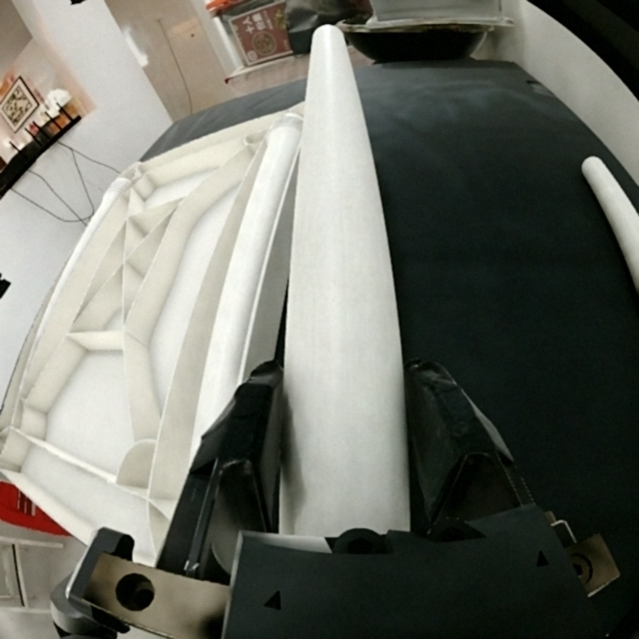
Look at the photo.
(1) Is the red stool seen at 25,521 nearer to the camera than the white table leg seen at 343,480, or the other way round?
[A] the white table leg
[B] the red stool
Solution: A
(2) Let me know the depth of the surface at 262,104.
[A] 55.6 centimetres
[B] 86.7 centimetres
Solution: A
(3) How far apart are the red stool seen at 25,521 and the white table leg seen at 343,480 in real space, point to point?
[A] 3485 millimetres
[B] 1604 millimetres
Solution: B
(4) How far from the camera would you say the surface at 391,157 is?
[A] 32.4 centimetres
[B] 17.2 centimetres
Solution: A
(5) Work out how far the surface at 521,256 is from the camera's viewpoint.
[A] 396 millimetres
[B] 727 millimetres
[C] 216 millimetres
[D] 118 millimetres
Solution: C
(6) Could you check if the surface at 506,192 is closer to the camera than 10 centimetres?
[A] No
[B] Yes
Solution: A
